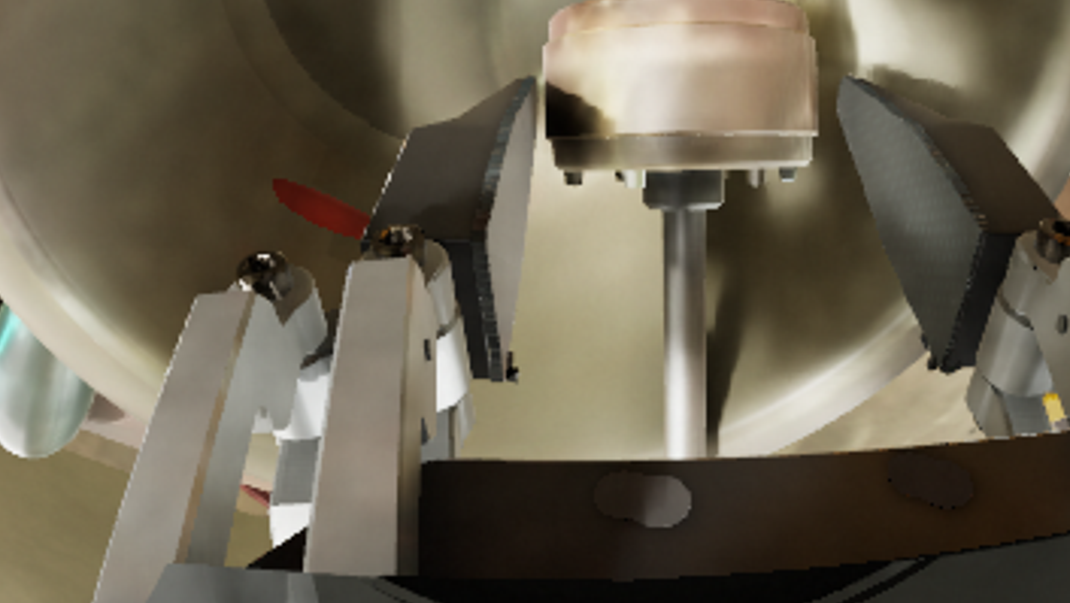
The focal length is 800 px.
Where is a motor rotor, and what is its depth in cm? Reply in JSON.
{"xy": [701, 68], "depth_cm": 11.2}
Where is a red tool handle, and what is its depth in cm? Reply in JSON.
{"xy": [344, 213], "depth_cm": 16.2}
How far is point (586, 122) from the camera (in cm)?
11.9
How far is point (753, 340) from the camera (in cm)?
15.3
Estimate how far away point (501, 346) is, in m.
0.089
